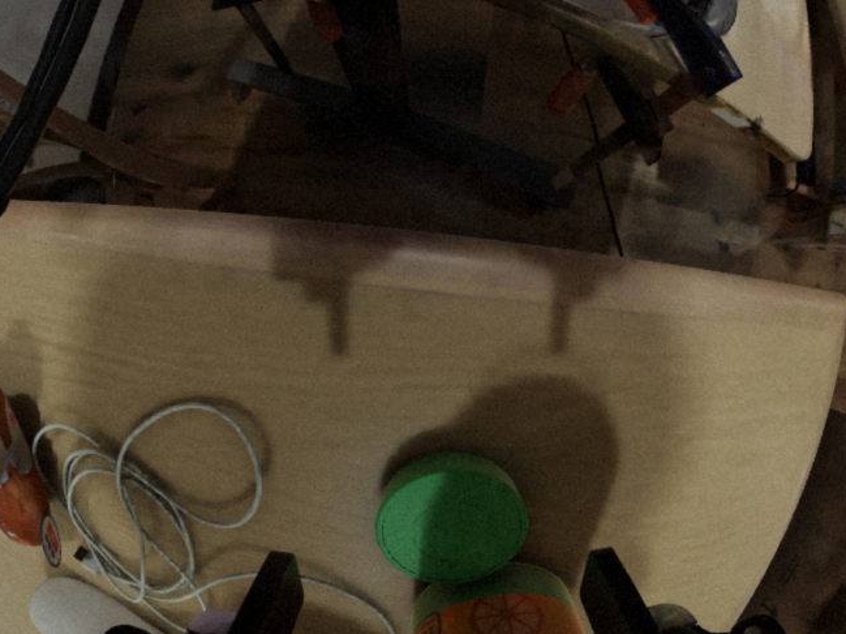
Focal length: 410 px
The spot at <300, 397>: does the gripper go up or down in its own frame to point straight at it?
up
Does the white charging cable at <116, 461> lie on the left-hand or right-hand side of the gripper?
left
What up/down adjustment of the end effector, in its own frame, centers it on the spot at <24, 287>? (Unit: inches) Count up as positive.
3.1
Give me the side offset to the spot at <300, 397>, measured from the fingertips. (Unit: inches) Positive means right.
-2.5
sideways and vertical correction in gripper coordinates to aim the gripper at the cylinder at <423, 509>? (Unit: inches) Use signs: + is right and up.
(-0.3, -0.6)
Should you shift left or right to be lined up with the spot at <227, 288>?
left
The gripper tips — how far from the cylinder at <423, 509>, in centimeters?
5.2
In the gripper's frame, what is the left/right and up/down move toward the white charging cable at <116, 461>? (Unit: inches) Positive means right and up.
(-7.1, -0.7)
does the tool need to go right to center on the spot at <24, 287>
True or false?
False.
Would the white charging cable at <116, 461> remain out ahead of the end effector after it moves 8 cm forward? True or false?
False.
